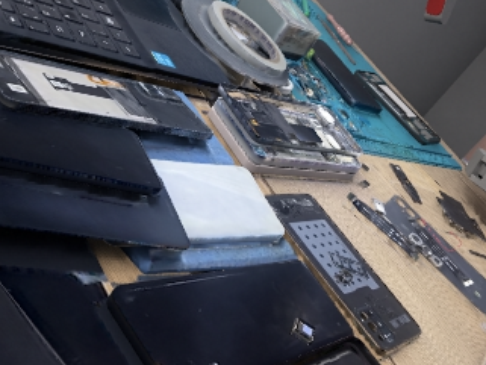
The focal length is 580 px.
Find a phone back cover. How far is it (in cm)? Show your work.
Pixel: (388, 318)
Endpoints: (284, 193), (404, 343)
Size in pixels = sqrt((404 - 284)^2 + (343 - 193)^2) = 192 px
Physical size ≈ 16.3 cm
Distance from the camera = focal length * physical size / size in pixels = 580 * 16.3 / 192 = 49.2 cm
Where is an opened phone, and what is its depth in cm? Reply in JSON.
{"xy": [43, 87], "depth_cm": 38.0}
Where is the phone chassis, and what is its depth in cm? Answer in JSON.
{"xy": [277, 131], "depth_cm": 54.2}
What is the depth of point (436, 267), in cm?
59.0
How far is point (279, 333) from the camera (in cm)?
36.5
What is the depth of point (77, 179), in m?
0.326
